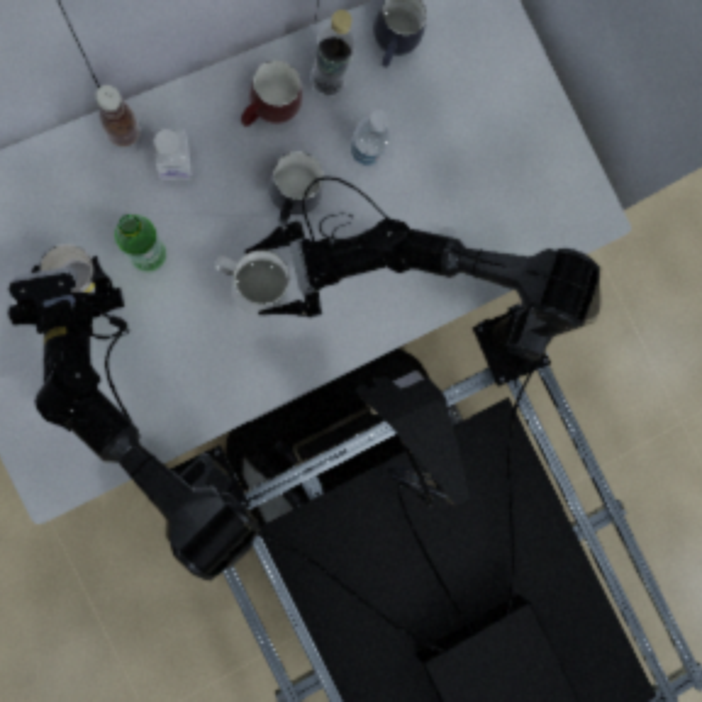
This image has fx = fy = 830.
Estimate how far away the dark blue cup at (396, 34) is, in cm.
146.8
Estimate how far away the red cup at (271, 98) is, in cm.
139.7
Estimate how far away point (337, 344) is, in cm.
146.0
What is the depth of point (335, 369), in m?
1.46
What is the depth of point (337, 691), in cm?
146.0
